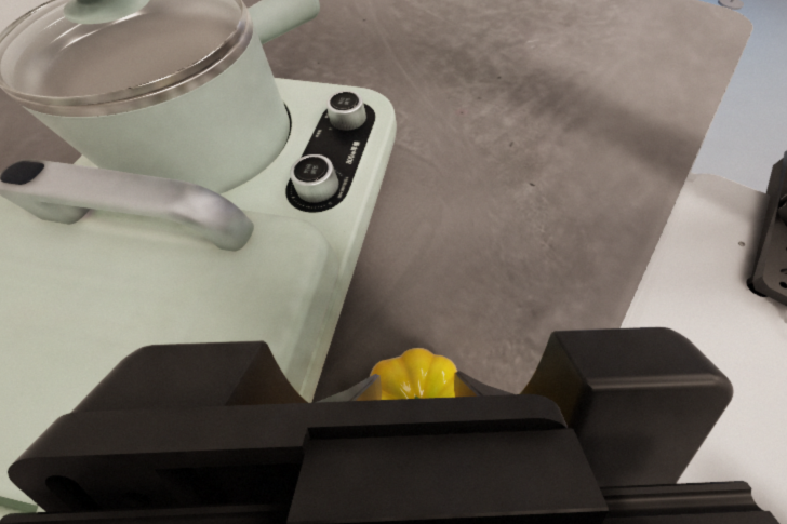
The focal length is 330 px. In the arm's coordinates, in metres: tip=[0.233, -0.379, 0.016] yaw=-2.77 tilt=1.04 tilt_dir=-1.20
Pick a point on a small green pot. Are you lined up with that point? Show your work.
Small green pot: at (149, 136)
Going straight down, the gripper lands at: (418, 393)
Error right in the picture ≈ -0.167 m
Error up in the picture ≈ 0.149 m
Picture right, in the arm's axes = (cos(yaw), sin(yaw)) = (cos(-2.77), sin(-2.77)) = (-0.932, -0.363)
Picture up, in the arm's axes = (-sin(yaw), cos(yaw)) = (0.363, -0.932)
Move = error right × picture right + error up × picture up = -0.167 × (-0.932, -0.363) + 0.149 × (0.363, -0.932) = (0.210, -0.078) m
New position = tip + move = (0.233, -0.379) + (0.210, -0.078) = (0.443, -0.457) m
Length of the move = √(0.210² + (-0.078)²) = 0.224 m
Lined up (within 0.02 m)? 0.224 ≥ 0.02, so no
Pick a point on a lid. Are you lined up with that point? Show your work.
Lid: at (136, 24)
Going straight down, the gripper lands at: (418, 393)
Error right in the picture ≈ -0.166 m
Error up in the picture ≈ 0.201 m
Picture right, in the arm's axes = (cos(yaw), sin(yaw)) = (cos(-2.77), sin(-2.77)) = (-0.932, -0.363)
Picture up, in the arm's axes = (-sin(yaw), cos(yaw)) = (0.363, -0.932)
Move = error right × picture right + error up × picture up = -0.166 × (-0.932, -0.363) + 0.201 × (0.363, -0.932) = (0.228, -0.127) m
New position = tip + move = (0.233, -0.379) + (0.228, -0.127) = (0.461, -0.506) m
Length of the move = √(0.228² + (-0.127)²) = 0.261 m
Lined up (within 0.02 m)? 0.261 ≥ 0.02, so no
